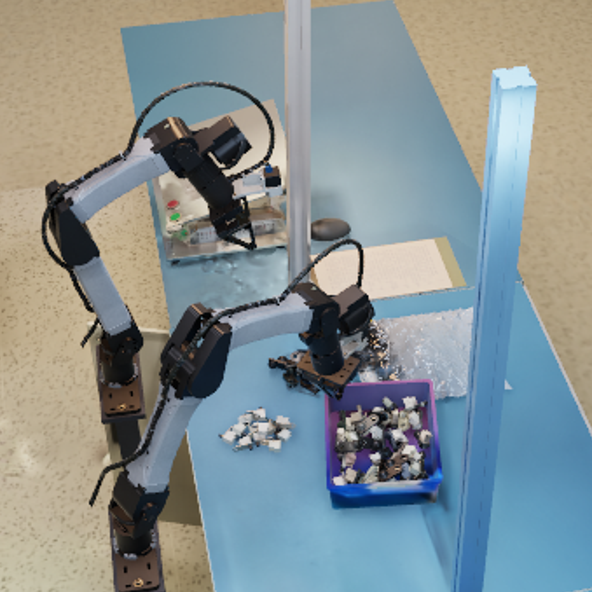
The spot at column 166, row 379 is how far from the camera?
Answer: ~2.19m
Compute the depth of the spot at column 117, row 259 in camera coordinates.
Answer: ~4.24m
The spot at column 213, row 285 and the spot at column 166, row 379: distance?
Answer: ~0.73m
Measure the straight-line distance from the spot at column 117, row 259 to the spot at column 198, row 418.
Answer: ~1.69m
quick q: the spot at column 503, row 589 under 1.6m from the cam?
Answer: nope
